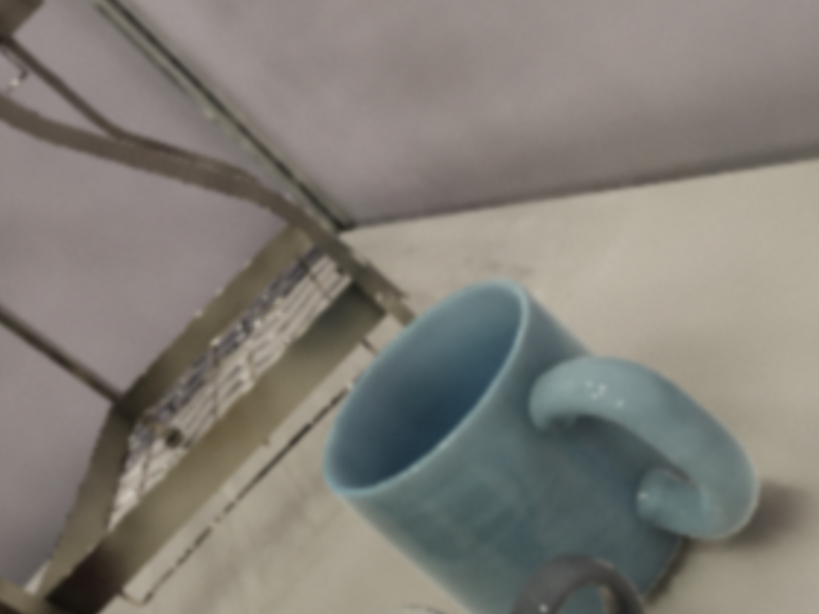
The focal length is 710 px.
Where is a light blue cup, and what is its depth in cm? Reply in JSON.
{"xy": [563, 442], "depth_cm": 20.4}
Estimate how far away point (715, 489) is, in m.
0.185
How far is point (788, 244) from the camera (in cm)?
30.2
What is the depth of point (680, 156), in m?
0.446
